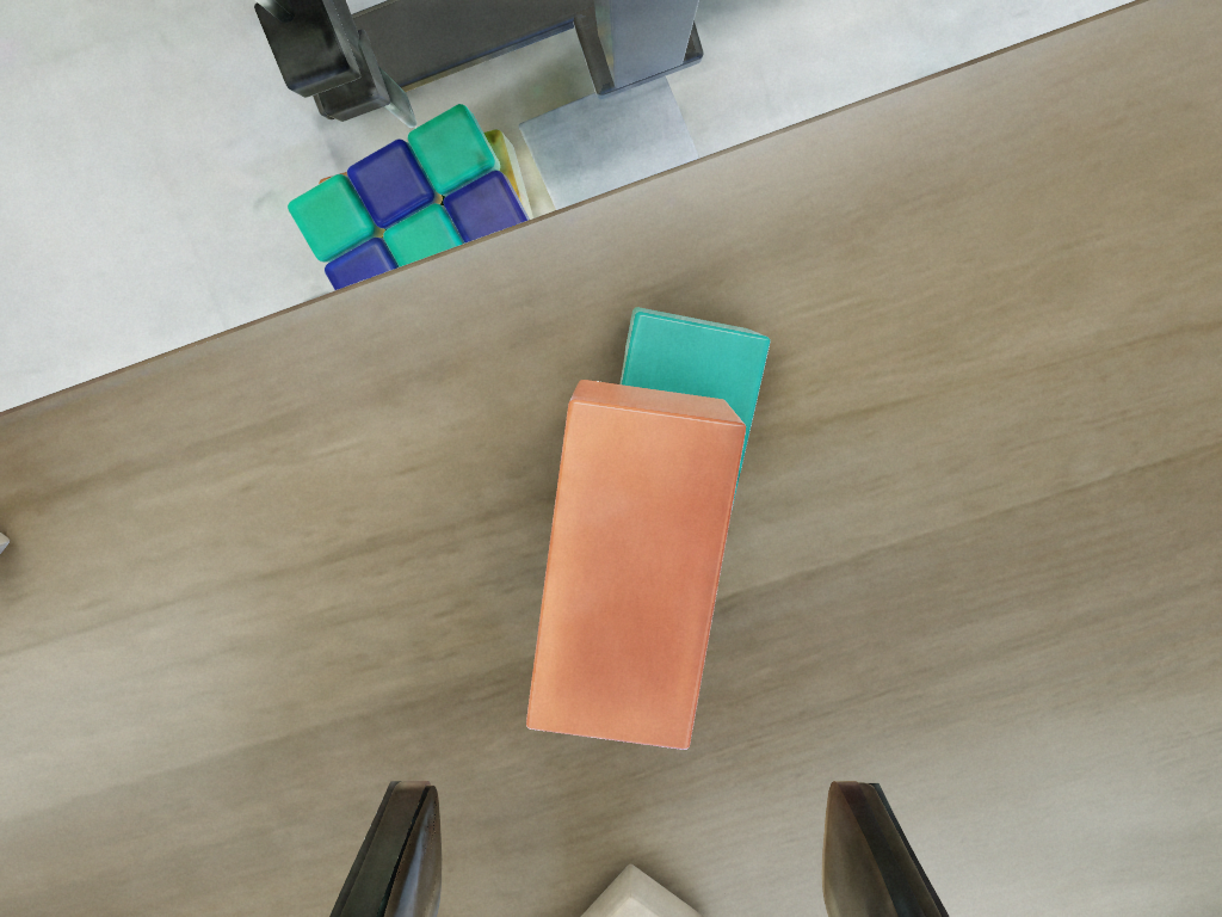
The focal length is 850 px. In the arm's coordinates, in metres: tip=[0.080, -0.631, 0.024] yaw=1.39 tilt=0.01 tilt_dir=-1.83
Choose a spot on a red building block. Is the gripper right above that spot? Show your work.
Red building block: at (631, 459)
Spot straight below the gripper: (628, 680)
Offset right in the picture ~ 0.000 m
Offset up in the picture ~ 0.054 m
Picture right, in the arm's axes = (cos(yaw), sin(yaw)) = (cos(1.39), sin(1.39)) = (0.180, 0.984)
Picture up, in the arm's axes = (-sin(yaw), cos(yaw)) = (-0.984, 0.180)
Move = offset right * picture right + offset up * picture up = 0.000 * (0.180, 0.984) + 0.054 * (-0.984, 0.180) = (-0.053, 0.010) m
Goal = tip + move = (0.080, -0.631) + (-0.053, 0.010) = (0.027, -0.621) m
Length of the move = sqrt((-0.053)**2 + 0.010**2) = 0.054 m
Lined up (within 0.02 m)? 0.054 >= 0.02, so no
